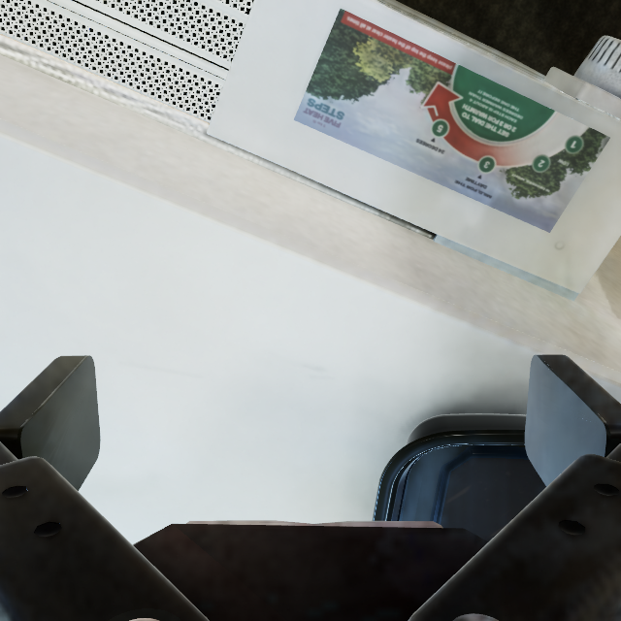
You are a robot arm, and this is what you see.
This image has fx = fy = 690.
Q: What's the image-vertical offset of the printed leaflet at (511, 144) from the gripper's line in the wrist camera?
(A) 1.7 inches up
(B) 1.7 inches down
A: (A) 1.7 inches up
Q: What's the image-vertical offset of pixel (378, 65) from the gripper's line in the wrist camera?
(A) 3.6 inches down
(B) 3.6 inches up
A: (B) 3.6 inches up
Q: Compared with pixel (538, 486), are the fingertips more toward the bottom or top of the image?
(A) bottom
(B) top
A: (B) top
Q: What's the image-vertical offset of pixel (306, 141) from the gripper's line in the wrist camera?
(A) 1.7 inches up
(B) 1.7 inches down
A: (A) 1.7 inches up
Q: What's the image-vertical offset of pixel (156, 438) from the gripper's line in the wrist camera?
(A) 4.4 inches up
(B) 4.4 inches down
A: (B) 4.4 inches down
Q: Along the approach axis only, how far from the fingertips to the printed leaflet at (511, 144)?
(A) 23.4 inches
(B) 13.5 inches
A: (B) 13.5 inches
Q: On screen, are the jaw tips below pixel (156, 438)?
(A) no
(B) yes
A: (A) no
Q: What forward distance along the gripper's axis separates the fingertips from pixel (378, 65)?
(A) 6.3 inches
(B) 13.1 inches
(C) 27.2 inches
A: (B) 13.1 inches
